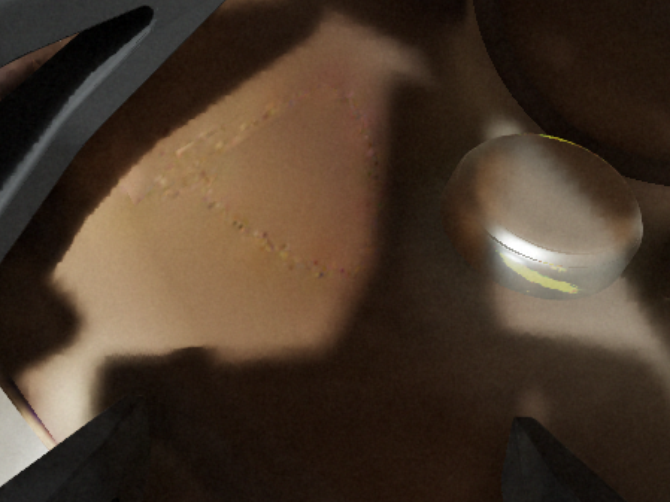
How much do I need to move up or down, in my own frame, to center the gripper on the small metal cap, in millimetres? 15 mm up
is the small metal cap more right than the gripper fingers yes
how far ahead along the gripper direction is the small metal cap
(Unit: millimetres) 63 mm
